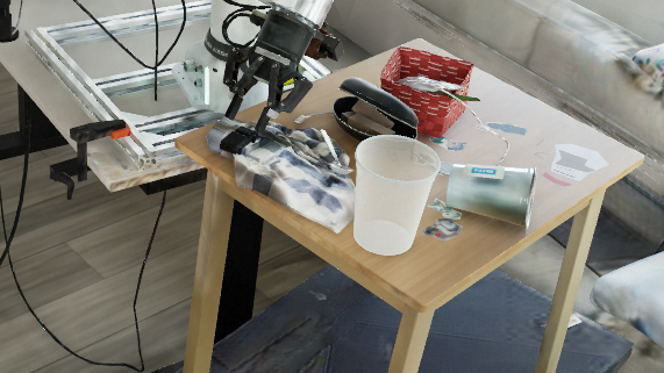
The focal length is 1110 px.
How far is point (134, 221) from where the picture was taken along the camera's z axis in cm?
305.5

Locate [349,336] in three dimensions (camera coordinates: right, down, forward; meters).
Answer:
(0.035, 0.296, 2.194)

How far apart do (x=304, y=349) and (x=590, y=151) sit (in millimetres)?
685

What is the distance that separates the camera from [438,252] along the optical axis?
5.118 feet

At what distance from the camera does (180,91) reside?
227.9cm

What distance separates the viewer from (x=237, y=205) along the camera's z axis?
2.229m

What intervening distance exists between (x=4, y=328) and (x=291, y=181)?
1.301m

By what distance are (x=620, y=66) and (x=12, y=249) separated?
163.2 centimetres

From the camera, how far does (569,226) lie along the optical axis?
2738 millimetres

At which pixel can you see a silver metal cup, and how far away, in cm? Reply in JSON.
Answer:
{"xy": [485, 195], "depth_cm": 160.0}

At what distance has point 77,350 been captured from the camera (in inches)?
103.54

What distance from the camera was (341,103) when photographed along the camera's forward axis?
1830mm

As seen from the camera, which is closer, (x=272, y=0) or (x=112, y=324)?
(x=272, y=0)

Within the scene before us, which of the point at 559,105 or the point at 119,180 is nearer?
the point at 119,180

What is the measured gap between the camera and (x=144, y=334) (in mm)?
2700

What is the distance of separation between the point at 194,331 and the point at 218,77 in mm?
487

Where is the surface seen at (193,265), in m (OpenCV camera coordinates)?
(-0.361, 0.207, 2.932)

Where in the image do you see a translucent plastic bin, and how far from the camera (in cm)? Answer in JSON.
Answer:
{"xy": [393, 178], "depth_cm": 157.5}

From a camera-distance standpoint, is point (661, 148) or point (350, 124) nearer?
point (350, 124)
